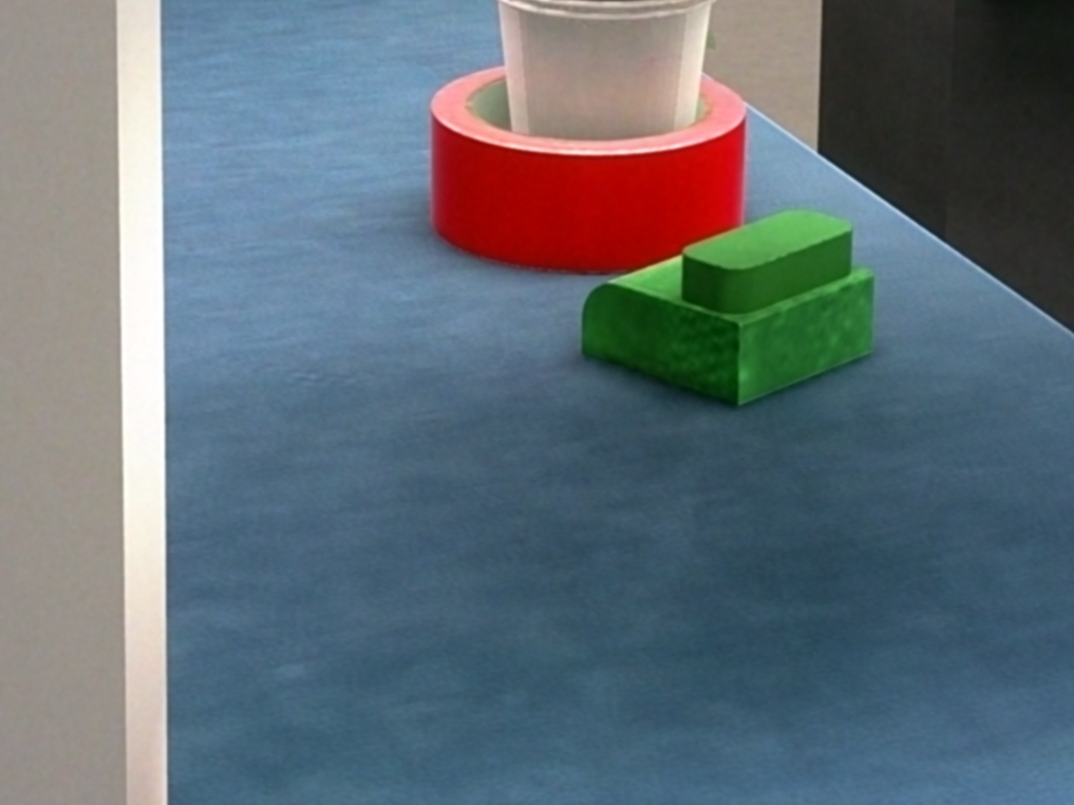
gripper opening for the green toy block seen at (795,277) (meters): 0.05
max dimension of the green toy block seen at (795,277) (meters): 0.08
